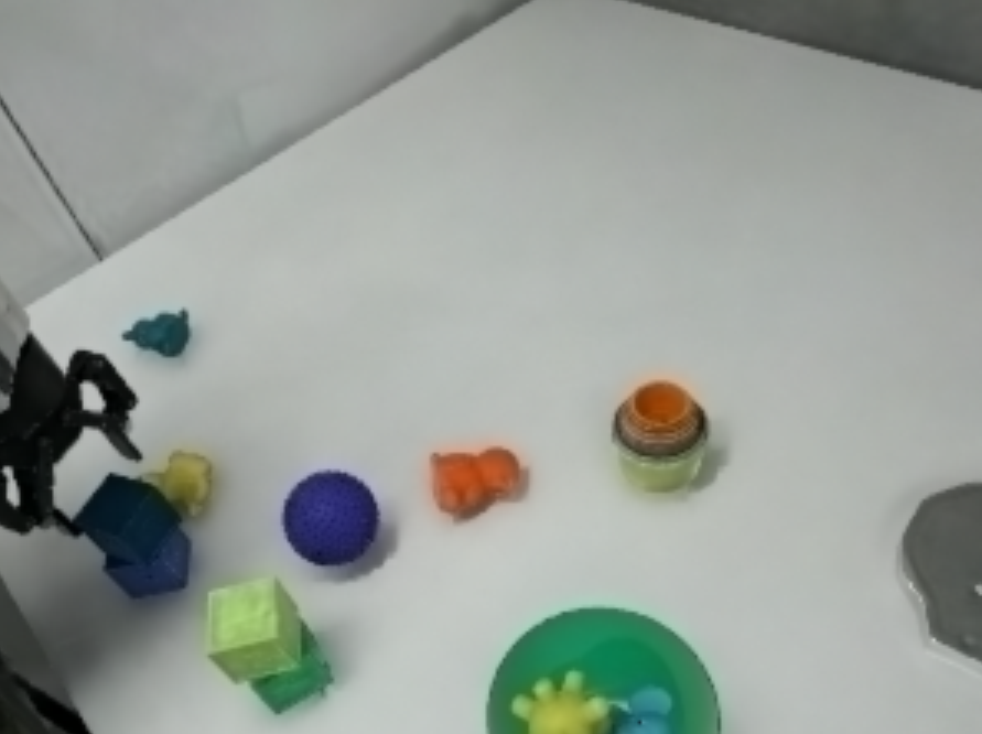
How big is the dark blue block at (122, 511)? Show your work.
Physical span ~ 7.5 cm
Edge pixels: (96, 491), (165, 546)
Span in pixels = sqrt((165 - 96)**2 + (546 - 491)**2) = 88 px
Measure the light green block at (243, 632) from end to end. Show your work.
Physical span ~ 7.5 cm
Edge pixels: (205, 641), (300, 619)
Span in pixels = sqrt((300 - 205)**2 + (641 - 619)**2) = 98 px
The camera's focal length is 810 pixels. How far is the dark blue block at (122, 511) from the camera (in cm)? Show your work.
Distance from the camera = focal length * physical span / span in pixels = 810 * 7.5 / 88 = 69.0 cm
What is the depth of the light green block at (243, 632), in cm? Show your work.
Distance from the camera = focal length * physical span / span in pixels = 810 * 7.5 / 98 = 62.0 cm
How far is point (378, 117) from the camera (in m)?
1.24
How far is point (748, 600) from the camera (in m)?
0.65
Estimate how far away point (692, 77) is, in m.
1.14
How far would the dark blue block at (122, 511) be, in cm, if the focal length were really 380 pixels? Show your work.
Distance from the camera = focal length * physical span / span in pixels = 380 * 7.5 / 88 = 32.4 cm
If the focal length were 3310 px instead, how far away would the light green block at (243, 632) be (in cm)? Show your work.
Distance from the camera = focal length * physical span / span in pixels = 3310 * 7.5 / 98 = 253.3 cm
